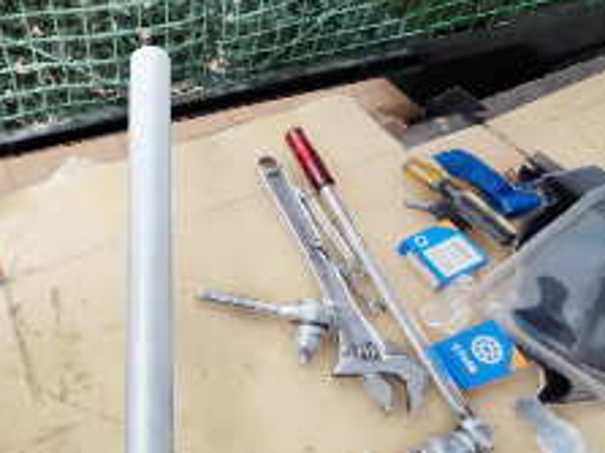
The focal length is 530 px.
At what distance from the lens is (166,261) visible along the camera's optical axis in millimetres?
78

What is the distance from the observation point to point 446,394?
42.7 centimetres

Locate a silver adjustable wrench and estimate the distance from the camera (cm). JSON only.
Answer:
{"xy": [381, 359], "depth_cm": 42.8}

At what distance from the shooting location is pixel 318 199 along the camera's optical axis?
1.749 ft

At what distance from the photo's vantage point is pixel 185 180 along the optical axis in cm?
52.2

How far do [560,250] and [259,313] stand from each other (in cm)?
25.1

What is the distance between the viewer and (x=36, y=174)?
1322 mm

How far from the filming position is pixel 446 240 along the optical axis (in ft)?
1.66

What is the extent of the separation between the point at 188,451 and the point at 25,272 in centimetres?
20.9

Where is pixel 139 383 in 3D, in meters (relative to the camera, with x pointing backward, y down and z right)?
(-0.071, 0.023, -0.024)

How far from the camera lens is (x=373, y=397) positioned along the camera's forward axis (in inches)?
16.53

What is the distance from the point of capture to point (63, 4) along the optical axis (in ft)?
1.57

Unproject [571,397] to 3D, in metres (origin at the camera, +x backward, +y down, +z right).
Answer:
(-0.435, 0.122, 0.170)

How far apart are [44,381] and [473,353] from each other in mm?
323
